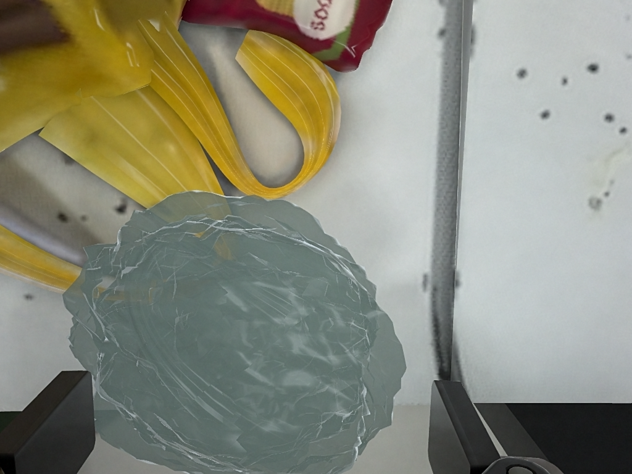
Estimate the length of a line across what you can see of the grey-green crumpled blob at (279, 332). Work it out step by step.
True size ~ 12.4 cm
Endpoints: (70, 332), (394, 332)
Size in pixels = 394 - 70 = 324 px
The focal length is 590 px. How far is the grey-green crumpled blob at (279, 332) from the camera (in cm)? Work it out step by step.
Depth = focal length * true size / size in pixels = 590 * 12.4 / 324 = 22.6 cm
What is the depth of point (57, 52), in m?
0.200
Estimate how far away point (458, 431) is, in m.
0.122
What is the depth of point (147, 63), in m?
0.209
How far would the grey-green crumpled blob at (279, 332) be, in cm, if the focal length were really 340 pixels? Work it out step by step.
Depth = focal length * true size / size in pixels = 340 * 12.4 / 324 = 13.0 cm
